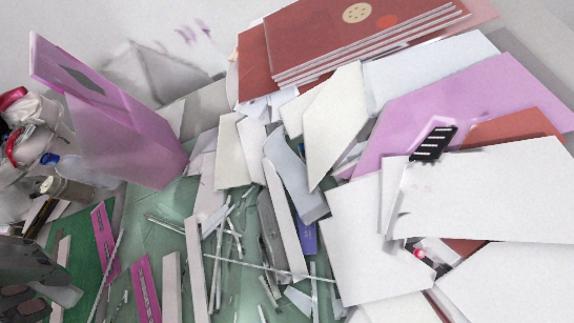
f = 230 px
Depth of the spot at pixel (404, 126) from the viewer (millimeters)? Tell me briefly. Looks like 336 millimeters.
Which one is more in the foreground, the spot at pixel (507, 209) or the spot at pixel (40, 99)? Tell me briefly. The spot at pixel (507, 209), I think.
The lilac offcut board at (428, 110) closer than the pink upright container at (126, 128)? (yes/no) Yes
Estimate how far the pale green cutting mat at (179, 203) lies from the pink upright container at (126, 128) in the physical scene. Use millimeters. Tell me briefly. I get 183 millimeters.
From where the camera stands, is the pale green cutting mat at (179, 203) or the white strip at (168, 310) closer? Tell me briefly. Looks like the white strip.
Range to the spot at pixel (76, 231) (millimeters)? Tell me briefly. 601 millimeters from the camera.
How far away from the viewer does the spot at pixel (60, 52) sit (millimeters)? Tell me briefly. 417 millimeters.
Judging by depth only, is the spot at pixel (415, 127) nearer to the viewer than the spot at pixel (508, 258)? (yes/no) No
